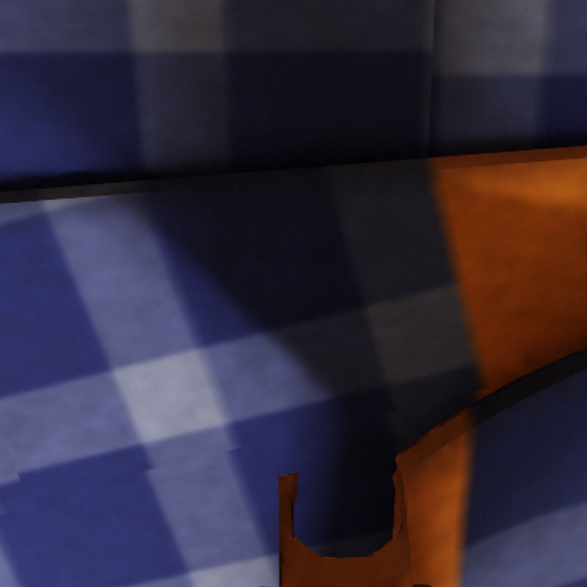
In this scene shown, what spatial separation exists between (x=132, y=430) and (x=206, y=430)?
0.011 metres

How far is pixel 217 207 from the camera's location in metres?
0.116

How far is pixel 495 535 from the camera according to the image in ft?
0.342

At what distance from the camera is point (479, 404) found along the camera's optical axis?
0.097 meters

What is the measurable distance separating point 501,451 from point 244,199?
1.88 inches

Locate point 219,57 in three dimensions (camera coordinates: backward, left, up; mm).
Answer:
(-112, 10, 32)

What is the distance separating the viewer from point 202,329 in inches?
4.85

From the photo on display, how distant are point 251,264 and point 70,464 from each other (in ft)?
0.148

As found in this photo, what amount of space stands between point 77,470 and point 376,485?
0.048m

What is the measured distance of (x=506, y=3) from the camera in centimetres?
10.7

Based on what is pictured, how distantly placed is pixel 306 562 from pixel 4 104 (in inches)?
2.97

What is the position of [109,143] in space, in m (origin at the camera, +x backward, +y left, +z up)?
(-0.117, 0.026, 0.021)

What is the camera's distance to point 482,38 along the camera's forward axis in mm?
109

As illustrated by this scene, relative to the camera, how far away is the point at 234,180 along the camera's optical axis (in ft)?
0.377

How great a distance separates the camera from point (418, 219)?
0.115m

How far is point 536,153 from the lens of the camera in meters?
0.112

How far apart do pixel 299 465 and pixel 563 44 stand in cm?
7.4

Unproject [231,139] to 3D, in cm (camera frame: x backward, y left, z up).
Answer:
(-11.6, 0.9, 2.2)
